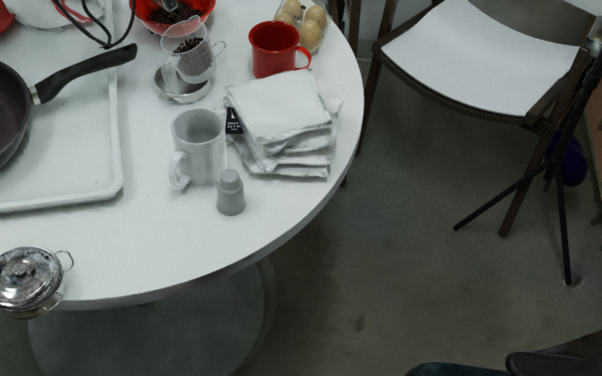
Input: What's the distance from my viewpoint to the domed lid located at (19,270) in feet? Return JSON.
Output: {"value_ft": 3.2}
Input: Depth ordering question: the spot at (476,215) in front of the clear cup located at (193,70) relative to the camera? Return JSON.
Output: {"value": false}
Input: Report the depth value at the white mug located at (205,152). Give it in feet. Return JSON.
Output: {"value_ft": 3.6}
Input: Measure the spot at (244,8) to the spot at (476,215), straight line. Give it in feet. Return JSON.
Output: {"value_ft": 2.9}
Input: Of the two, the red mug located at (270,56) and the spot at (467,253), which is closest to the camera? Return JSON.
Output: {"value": "red mug located at (270,56)"}
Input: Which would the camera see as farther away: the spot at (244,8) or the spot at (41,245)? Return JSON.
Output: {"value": "spot at (244,8)"}
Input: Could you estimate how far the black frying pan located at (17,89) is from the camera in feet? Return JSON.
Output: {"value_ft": 4.0}
